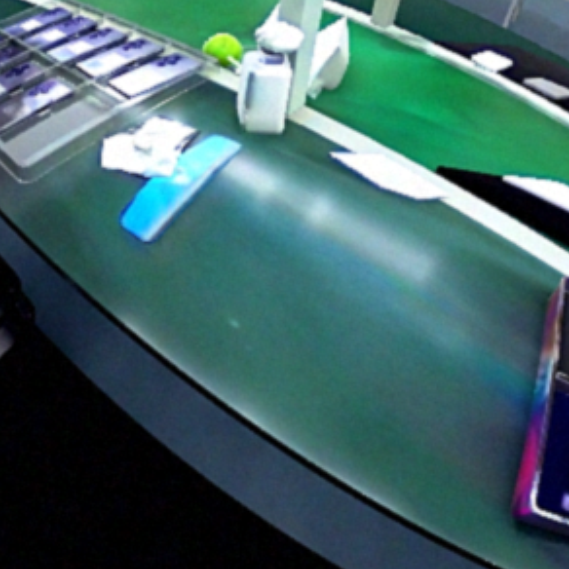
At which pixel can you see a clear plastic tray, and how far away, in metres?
[82,113], 0.688 metres

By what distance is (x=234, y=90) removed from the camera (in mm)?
770

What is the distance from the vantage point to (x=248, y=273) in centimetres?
54.4

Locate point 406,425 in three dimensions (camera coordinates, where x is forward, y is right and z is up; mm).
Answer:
(452, 121, -146)

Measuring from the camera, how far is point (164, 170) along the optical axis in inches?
24.45

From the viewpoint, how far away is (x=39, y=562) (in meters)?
0.90

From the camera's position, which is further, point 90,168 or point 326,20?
point 326,20

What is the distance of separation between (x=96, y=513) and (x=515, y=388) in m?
0.99

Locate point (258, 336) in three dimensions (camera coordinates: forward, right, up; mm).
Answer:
(497, -28, -55)

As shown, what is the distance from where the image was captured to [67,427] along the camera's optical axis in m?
1.11

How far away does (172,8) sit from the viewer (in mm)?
995

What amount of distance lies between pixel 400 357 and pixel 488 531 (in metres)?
0.21

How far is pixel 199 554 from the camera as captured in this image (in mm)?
978

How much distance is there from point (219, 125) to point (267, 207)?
0.637 feet

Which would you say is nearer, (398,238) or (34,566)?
(398,238)

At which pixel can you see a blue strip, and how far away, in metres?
(152,223), 0.567 metres

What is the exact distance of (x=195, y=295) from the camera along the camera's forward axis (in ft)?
1.70

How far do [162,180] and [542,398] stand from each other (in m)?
0.55

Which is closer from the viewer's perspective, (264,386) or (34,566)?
(264,386)
